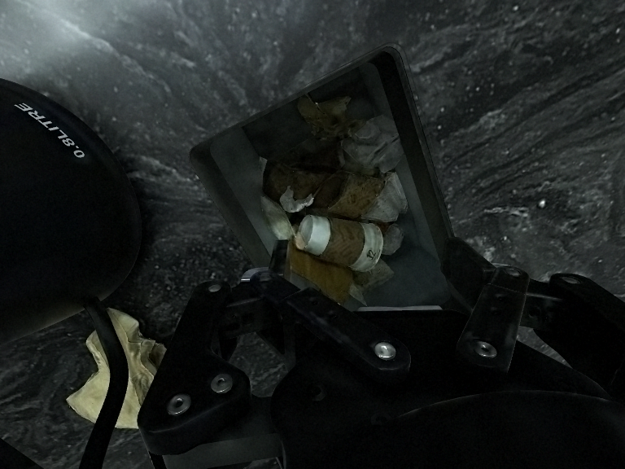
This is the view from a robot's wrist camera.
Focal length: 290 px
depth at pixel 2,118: 13.2 centimeters
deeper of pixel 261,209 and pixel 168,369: pixel 261,209
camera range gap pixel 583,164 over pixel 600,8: 3.5 centimeters
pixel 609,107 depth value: 19.2 centimeters
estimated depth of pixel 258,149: 50.3 centimeters
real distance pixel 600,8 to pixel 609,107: 6.0 centimeters
